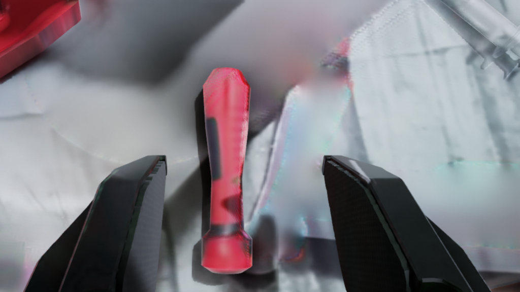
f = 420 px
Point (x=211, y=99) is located 3 centimetres from the end effector's fingertips.
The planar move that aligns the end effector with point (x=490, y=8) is 9 centimetres to the right and 3 centimetres up.
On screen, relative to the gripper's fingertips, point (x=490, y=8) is higher.
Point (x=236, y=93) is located 3 centimetres from the end effector's fingertips.
